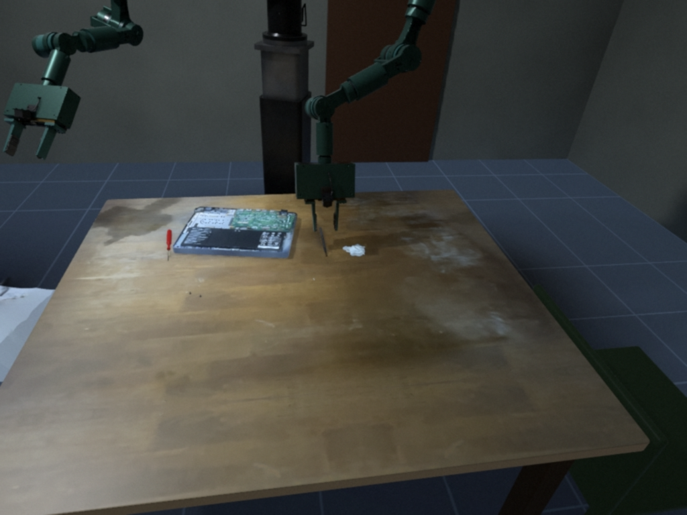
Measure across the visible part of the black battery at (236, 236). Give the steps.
Physical size ≈ 25.8 cm
Edges: (186, 234), (283, 239)
Apparent size = √((283 − 186)² + (239 − 234)²) = 97 px
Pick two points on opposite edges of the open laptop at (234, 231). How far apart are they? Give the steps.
Physical size ≈ 30.2 cm
Edges: (182, 229), (293, 234)
Apparent size = √((293 − 182)² + (234 − 229)²) = 111 px
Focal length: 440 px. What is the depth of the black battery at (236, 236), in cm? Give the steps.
Depth = focal length × physical size / apparent size = 440 × 25.8 / 97 = 117.0 cm
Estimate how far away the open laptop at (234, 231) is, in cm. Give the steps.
Depth = focal length × physical size / apparent size = 440 × 30.2 / 111 = 119.7 cm
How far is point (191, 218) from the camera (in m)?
1.263
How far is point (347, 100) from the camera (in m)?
1.125
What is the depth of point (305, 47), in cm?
131.0
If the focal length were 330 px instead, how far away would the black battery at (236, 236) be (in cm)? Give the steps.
Depth = focal length × physical size / apparent size = 330 × 25.8 / 97 = 87.8 cm
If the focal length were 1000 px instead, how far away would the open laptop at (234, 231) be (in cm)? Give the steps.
Depth = focal length × physical size / apparent size = 1000 × 30.2 / 111 = 272.1 cm
